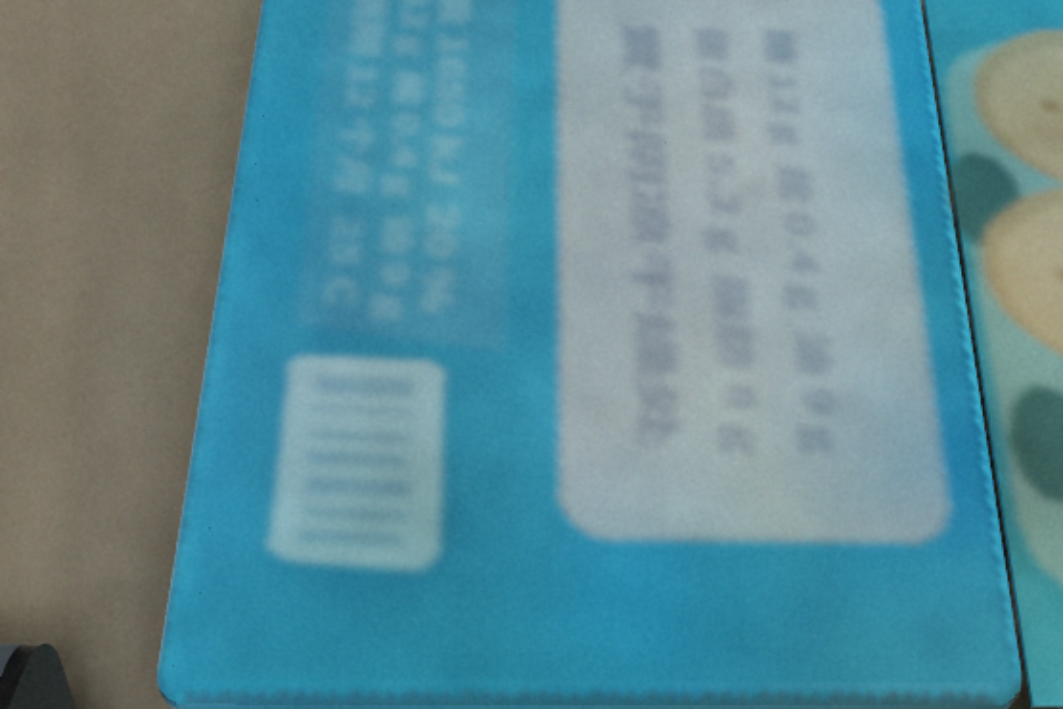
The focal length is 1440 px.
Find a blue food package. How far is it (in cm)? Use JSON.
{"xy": [567, 6], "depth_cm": 12.8}
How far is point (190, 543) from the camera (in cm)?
10.3
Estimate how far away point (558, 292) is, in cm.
11.3
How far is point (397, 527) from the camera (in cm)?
10.4
